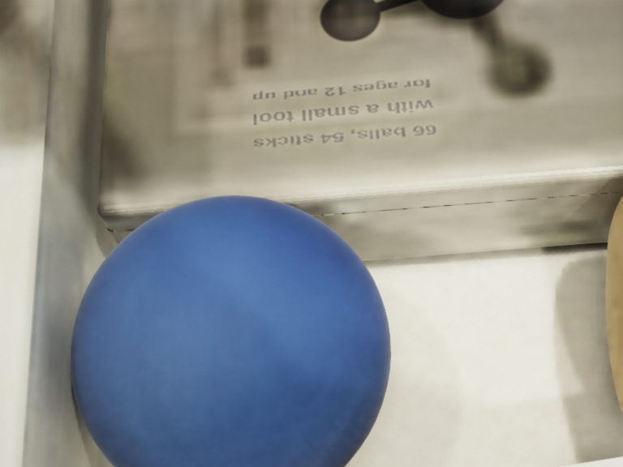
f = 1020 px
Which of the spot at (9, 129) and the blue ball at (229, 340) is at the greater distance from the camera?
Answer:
the spot at (9, 129)
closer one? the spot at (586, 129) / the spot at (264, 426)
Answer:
the spot at (264, 426)
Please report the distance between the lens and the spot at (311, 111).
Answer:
22.6 cm
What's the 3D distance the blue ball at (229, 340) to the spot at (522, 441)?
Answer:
8.5 cm
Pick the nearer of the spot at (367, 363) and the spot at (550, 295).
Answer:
the spot at (367, 363)
